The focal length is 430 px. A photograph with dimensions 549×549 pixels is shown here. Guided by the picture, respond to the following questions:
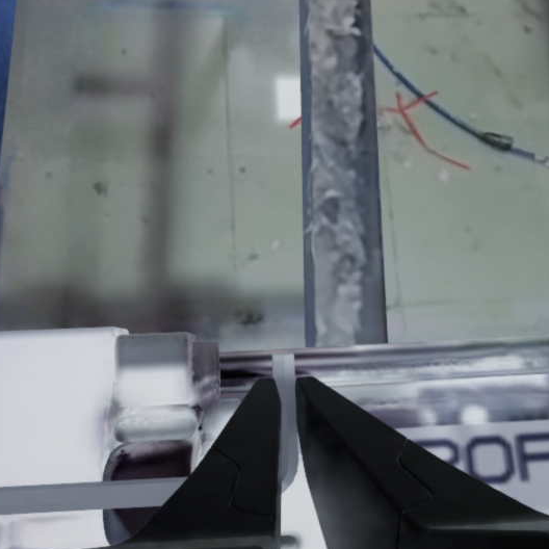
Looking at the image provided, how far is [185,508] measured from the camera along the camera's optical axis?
2.04 inches

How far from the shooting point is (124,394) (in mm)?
119

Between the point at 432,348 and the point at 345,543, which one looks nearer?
the point at 345,543

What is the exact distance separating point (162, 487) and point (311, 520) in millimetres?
38

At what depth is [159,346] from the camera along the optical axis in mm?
122

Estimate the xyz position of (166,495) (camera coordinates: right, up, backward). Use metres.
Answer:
(-0.024, -0.050, -0.096)

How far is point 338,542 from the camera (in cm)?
7.4

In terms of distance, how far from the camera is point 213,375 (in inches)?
5.82

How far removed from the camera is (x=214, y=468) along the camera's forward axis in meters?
0.06

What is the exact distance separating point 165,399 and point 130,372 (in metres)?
0.01

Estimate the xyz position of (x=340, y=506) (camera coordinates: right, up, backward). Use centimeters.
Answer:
(1.1, -3.8, -7.1)

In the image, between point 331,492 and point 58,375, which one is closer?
point 331,492

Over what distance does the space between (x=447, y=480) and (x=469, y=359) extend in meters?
0.20

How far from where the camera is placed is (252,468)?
61mm

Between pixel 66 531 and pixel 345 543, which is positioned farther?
pixel 66 531

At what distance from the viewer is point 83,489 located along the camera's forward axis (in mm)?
95

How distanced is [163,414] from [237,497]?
7.5 centimetres

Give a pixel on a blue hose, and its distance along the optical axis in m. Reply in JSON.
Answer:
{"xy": [492, 136], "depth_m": 1.151}
